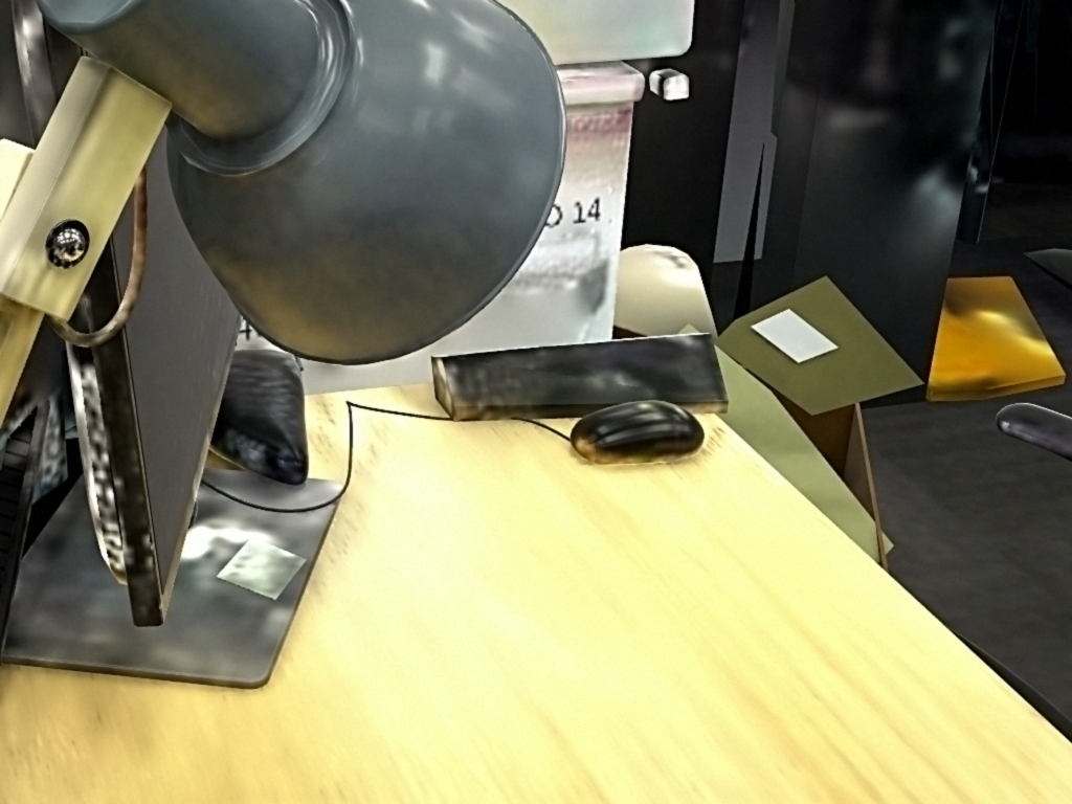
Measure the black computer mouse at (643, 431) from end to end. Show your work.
Real span ~ 10.7 cm
Endpoints: (569, 437), (703, 428)
Apparent span = sqrt((703 - 569)**2 + (437 - 428)**2) = 134 px
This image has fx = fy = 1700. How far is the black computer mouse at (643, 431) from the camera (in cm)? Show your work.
Depth = focal length * real span / apparent span = 1700 * 10.7 / 134 = 135.7 cm
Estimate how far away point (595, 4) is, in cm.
152.3
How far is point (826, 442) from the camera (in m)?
2.29
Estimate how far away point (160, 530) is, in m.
0.88
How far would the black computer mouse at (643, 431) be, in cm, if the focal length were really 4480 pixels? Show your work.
Depth = focal length * real span / apparent span = 4480 * 10.7 / 134 = 357.7 cm
